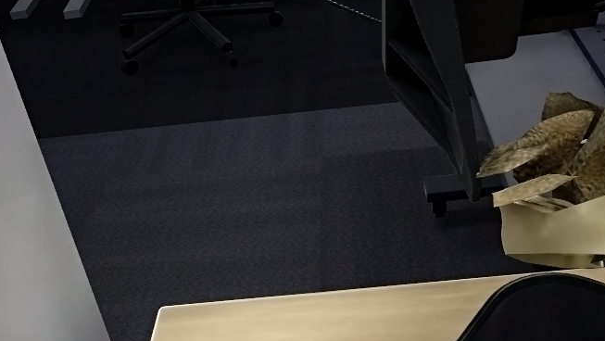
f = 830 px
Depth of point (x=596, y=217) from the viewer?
11.4 in.
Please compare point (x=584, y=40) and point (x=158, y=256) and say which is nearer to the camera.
Point (x=584, y=40).
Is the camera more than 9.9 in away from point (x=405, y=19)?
Yes.
